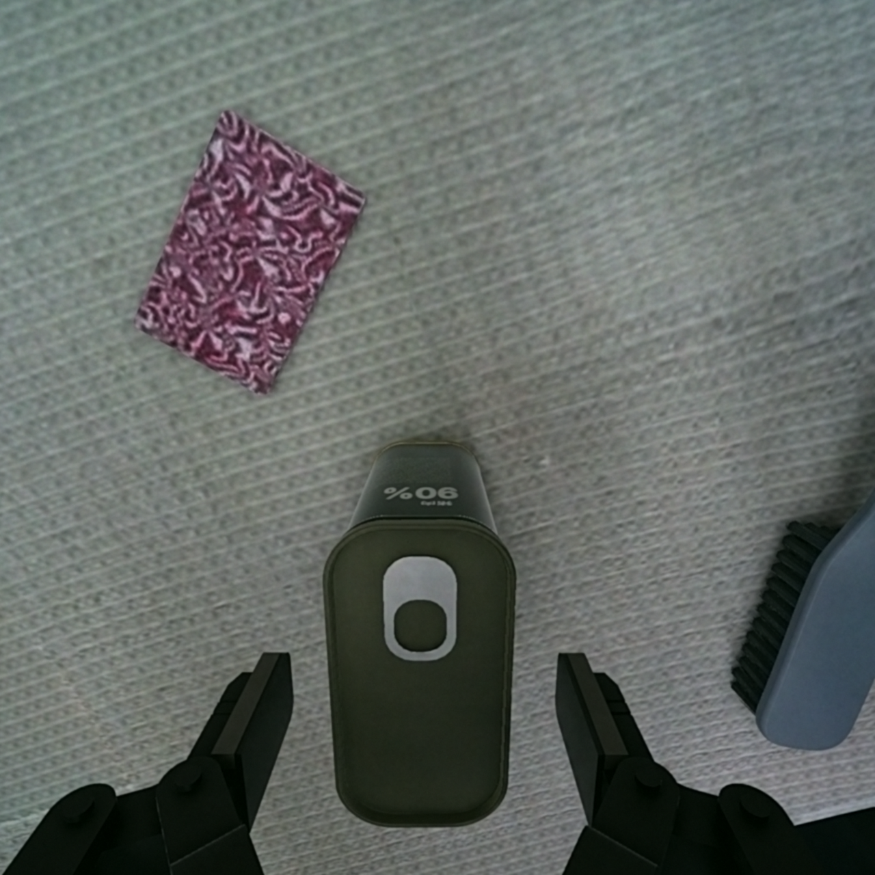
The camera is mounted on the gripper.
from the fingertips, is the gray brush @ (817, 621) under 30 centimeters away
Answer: yes
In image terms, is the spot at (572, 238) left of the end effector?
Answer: no
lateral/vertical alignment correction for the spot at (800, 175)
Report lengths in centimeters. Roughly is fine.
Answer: right 14 centimeters, then up 15 centimeters
